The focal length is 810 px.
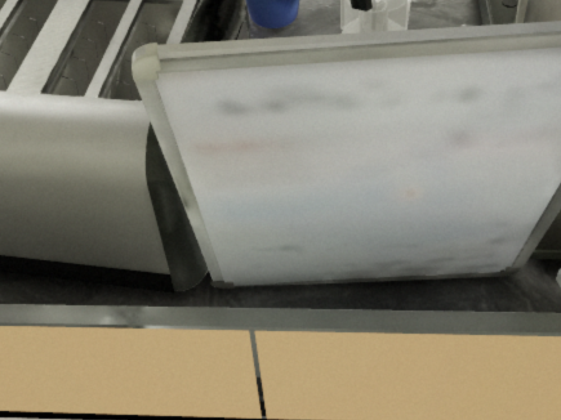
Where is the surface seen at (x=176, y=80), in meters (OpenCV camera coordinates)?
(-0.055, -0.068, 0.431)

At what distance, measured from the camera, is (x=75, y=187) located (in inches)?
25.25

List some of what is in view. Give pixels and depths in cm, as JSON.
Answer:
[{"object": "whiteboard", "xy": [308, 151], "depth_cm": 50.6}]

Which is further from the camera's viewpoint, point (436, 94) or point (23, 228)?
point (23, 228)

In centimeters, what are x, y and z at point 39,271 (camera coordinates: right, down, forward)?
(-22.2, 5.6, 74.0)

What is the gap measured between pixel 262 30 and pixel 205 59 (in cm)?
59.3

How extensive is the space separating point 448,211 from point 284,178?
0.443 feet

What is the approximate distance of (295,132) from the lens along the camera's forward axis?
1.588ft

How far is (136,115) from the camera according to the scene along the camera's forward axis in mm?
617

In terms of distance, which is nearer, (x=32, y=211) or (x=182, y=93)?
(x=182, y=93)

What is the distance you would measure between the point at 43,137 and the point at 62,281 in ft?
0.58

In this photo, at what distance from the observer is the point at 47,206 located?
2.187 ft

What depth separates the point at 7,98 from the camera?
25.10 inches

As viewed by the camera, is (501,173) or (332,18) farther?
(332,18)

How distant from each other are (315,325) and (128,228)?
18.8 centimetres

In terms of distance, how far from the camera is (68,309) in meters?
0.60

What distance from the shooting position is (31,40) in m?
0.77

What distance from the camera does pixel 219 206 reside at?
57.7 centimetres
